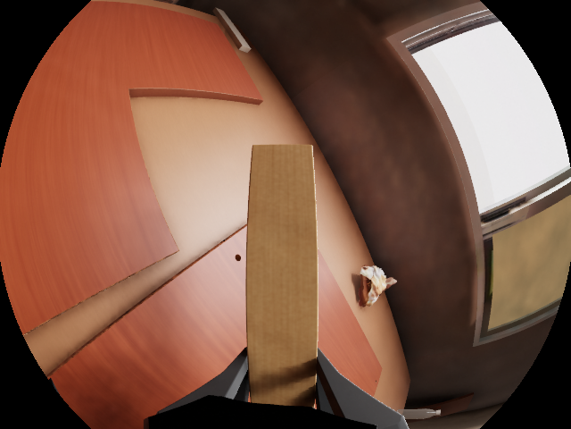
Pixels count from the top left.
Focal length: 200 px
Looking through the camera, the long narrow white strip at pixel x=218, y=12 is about 39.7 cm away.
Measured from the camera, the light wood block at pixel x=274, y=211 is 10.9 cm away.
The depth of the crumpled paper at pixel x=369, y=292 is 41.4 cm.
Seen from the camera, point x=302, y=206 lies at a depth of 11.0 cm.
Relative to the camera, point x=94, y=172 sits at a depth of 11.9 cm.
